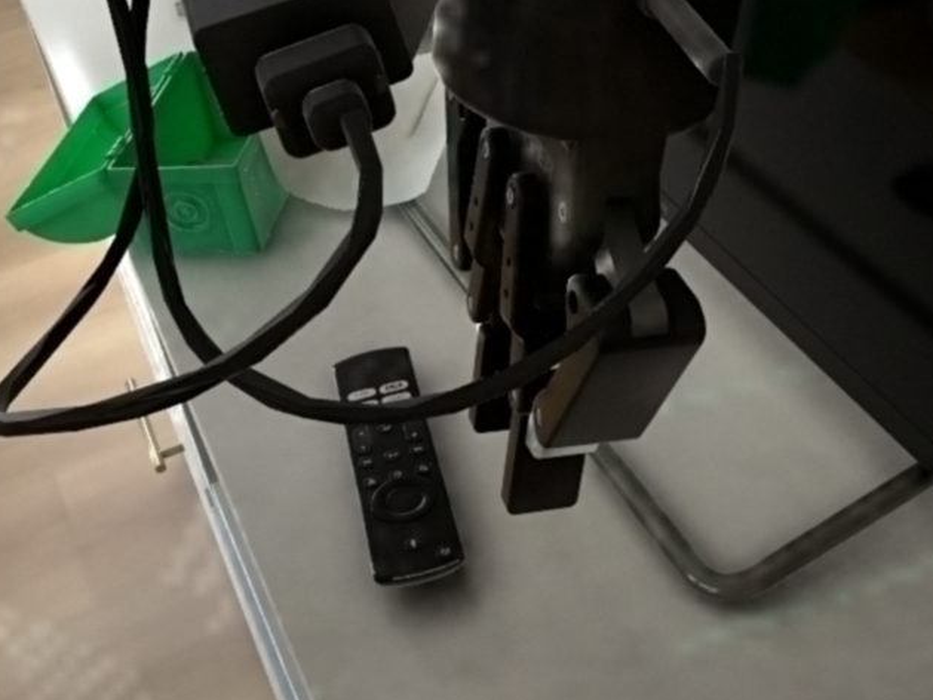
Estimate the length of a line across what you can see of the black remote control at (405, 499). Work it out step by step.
Actual size ≈ 3.9 cm
Edges: (360, 509), (447, 491)
Size in the image = √((447 - 360)² + (509 - 491)²) = 89 px
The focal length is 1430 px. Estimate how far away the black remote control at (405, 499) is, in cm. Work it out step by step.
Depth = focal length · actual size / size in the image = 1430 · 3.9 / 89 = 62.7 cm
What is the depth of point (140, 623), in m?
1.41
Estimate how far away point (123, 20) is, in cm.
28.7
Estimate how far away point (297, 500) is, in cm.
66.1
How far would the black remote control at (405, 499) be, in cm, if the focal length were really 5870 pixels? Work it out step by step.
Depth = focal length · actual size / size in the image = 5870 · 3.9 / 89 = 257.2 cm
